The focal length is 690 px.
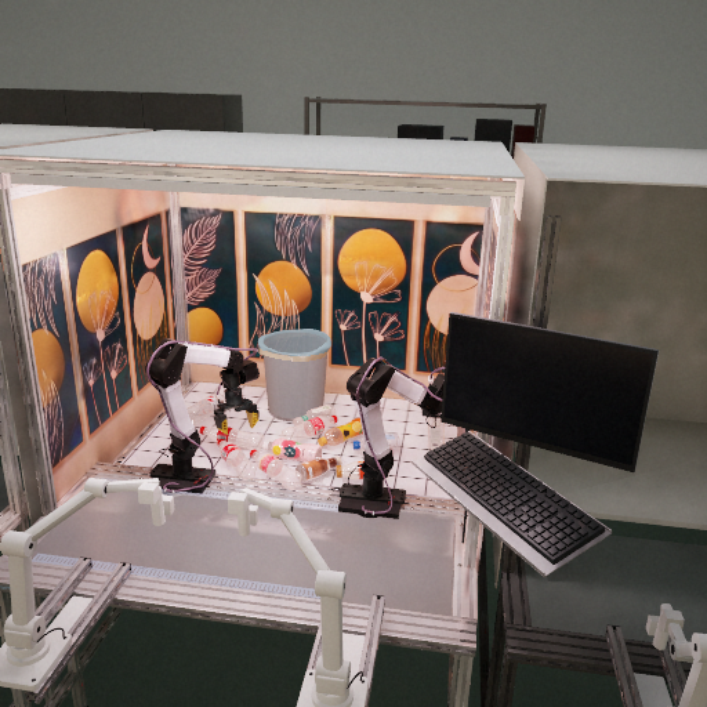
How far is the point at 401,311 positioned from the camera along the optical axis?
2.712 metres

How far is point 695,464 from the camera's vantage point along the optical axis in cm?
236.0

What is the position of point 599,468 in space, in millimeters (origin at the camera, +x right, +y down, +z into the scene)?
(834, 390, 2317)

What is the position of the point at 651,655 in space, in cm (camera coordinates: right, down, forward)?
(67.3, 68.3, 155.0)

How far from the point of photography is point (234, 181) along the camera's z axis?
1.541 m

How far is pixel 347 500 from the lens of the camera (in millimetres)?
2068

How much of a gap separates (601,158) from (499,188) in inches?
24.06

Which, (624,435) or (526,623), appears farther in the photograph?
(526,623)

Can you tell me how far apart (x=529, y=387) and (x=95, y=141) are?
1.427 m

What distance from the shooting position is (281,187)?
1.528 meters

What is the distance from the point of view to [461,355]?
152.0 cm

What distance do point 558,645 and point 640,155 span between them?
1392 mm

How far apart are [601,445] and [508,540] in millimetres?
281

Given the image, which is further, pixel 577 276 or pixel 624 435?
pixel 577 276

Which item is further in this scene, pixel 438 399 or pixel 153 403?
pixel 153 403

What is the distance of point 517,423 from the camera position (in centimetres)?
150.3

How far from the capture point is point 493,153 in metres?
1.945
